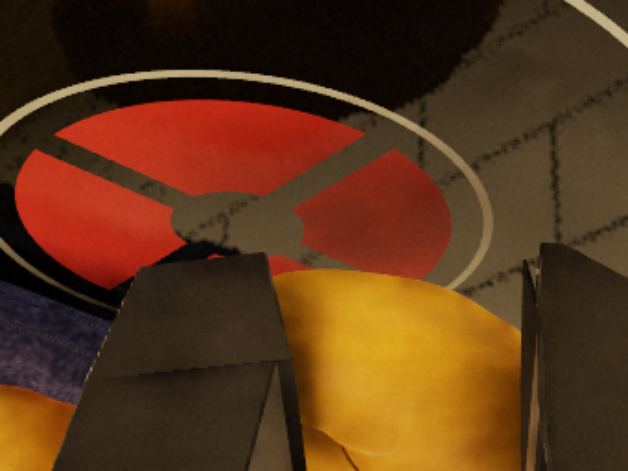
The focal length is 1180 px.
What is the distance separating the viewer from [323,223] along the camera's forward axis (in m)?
0.138

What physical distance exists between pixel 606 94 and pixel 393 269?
0.043 meters

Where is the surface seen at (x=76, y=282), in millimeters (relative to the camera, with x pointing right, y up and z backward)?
(-30, -6, -154)

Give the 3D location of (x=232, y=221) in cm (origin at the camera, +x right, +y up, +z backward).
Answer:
(-0.9, 0.2, -13.9)

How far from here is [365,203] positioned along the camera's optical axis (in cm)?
13.3

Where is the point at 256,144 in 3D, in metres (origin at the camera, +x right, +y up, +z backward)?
(-0.006, 0.010, -0.124)

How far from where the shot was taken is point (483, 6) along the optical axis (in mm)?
103

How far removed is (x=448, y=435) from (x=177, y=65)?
44 mm

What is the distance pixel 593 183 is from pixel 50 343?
0.069 meters

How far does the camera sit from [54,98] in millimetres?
119

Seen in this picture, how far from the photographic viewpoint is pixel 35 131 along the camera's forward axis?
125mm

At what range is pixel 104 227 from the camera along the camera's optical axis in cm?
14.1

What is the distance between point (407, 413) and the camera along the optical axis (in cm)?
9.1

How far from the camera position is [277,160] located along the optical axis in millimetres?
127

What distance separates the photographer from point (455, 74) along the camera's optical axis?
0.367 ft
